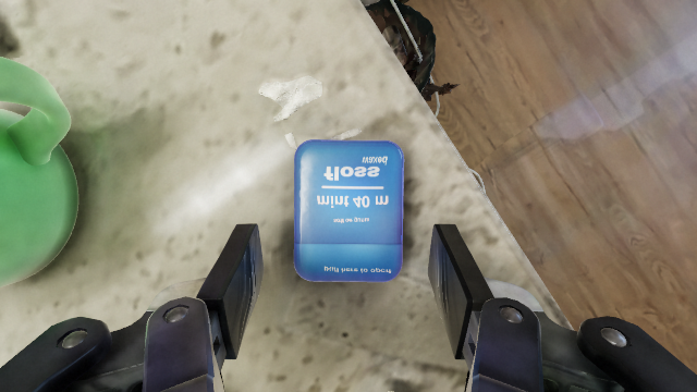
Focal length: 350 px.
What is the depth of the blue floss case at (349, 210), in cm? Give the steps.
Physical span ≈ 5.0 cm
Edges: (349, 140), (349, 282)
Span in the image = 282 - 140 = 142 px
Distance from the camera = focal length * physical span / span in the image = 350 * 5.0 / 142 = 12.3 cm
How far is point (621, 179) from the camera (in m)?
0.992
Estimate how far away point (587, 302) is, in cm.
100.3
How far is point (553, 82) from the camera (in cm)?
98.4
